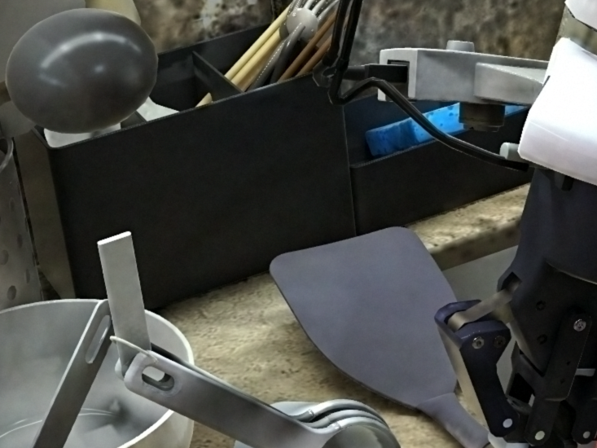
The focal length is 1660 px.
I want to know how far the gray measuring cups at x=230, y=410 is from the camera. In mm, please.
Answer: roughly 706 mm
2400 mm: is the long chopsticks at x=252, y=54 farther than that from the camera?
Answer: no
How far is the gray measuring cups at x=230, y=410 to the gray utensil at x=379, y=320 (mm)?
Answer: roughly 187 mm
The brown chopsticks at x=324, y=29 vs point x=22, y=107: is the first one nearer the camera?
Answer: no
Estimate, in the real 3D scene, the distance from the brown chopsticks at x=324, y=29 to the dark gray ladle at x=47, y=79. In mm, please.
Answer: roughly 271 mm
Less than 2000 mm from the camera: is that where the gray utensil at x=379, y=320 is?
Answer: yes
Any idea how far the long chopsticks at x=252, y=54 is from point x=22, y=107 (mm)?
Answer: roughly 267 mm
